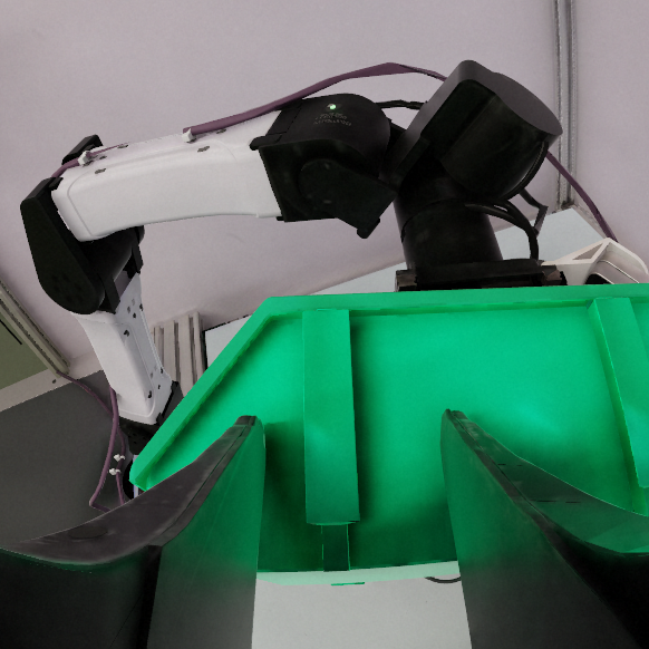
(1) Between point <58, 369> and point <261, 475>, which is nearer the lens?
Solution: point <261, 475>
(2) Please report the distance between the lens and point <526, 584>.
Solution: 7 cm
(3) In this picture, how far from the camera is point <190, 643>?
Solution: 7 cm
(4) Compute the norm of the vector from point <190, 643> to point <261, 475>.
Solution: 7 cm
